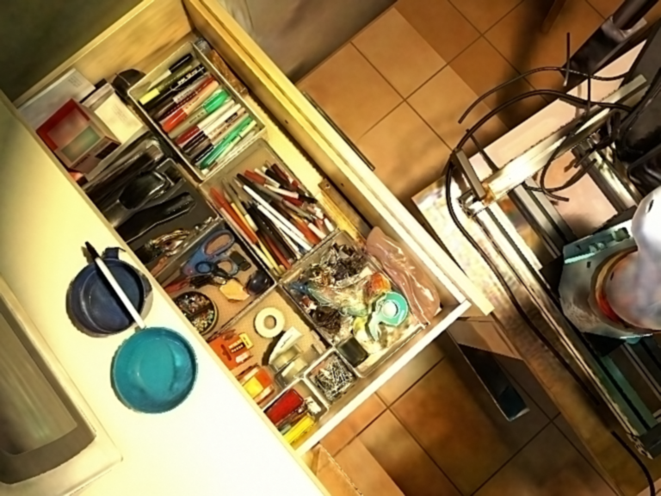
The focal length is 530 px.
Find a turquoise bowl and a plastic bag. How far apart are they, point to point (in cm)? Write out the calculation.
Turquoise bowl: pixel (167, 367), depth: about 77.5 cm
Plastic bag: pixel (417, 293), depth: about 91.1 cm
Difference across the image: about 39.7 cm
Depth difference = 91.1 - 77.5 = 13.6 cm
Distance = sqrt(difference across the image^2 + depth difference^2) = sqrt(39.7^2 + 13.6^2) = 42.0 cm
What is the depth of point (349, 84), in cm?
181.8
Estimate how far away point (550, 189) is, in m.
0.911
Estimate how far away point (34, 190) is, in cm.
82.0
